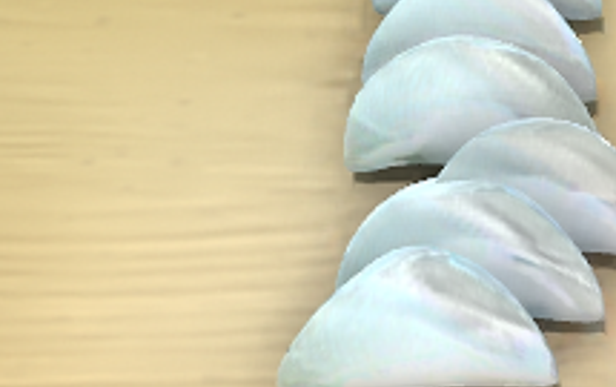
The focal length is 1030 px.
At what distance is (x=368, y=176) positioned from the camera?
0.630ft

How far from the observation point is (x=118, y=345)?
0.188m

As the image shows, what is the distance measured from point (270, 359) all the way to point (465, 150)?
1.99 inches

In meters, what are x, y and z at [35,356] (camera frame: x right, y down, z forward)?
(-0.048, 0.029, 0.190)

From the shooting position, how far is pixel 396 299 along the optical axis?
162 mm

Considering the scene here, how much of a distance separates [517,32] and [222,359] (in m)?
0.078

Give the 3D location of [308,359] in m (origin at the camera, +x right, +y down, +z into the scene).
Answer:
(0.000, 0.027, 0.167)

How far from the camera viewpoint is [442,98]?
17.6 centimetres

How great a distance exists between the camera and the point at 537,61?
17.2 centimetres

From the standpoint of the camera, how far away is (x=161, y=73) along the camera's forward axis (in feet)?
0.677

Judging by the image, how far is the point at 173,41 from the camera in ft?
0.684

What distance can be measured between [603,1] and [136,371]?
0.368ft

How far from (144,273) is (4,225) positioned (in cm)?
2.9

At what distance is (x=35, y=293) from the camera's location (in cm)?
19.4
